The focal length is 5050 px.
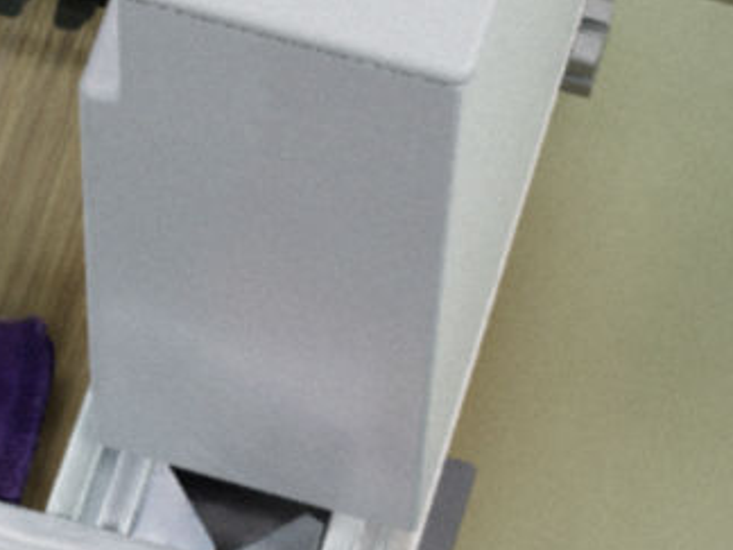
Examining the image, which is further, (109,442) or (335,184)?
(109,442)

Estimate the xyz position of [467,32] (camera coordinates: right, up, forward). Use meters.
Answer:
(0.037, 0.090, 1.867)

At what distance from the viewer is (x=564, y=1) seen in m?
2.25

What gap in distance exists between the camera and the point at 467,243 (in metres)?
2.08

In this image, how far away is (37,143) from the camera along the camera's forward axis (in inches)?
93.30

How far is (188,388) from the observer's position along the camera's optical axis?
2.18m

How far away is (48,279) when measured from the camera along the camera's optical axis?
92.10 inches

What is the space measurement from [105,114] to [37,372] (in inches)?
13.82

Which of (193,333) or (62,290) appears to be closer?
(193,333)

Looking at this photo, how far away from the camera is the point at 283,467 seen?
2.22 metres

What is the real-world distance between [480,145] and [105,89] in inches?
6.23

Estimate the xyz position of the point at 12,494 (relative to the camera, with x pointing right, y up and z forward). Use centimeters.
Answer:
(-15.9, -9.9, 226.9)

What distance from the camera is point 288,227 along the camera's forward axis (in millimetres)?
2010

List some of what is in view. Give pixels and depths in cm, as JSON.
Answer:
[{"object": "washing machine", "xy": [299, 112], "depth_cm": 191.9}]

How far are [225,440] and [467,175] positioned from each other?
0.27 m

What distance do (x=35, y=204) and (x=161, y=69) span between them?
1.457 ft

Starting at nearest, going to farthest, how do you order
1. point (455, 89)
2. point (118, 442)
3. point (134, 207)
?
point (455, 89) < point (134, 207) < point (118, 442)

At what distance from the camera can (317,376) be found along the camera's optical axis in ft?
6.98
